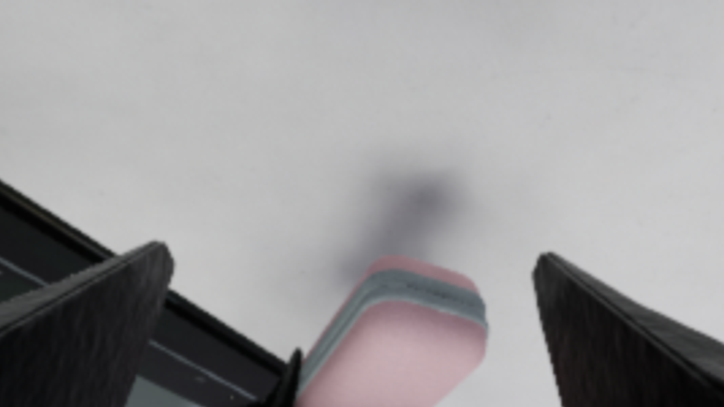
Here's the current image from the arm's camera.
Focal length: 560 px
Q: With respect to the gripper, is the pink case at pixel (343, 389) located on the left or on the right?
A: left
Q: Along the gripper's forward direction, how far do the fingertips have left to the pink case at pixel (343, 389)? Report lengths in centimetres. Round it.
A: around 3 centimetres
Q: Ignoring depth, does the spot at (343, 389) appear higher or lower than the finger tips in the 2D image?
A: lower
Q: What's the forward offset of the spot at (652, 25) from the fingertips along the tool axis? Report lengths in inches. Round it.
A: around 6 inches
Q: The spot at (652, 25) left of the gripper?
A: no
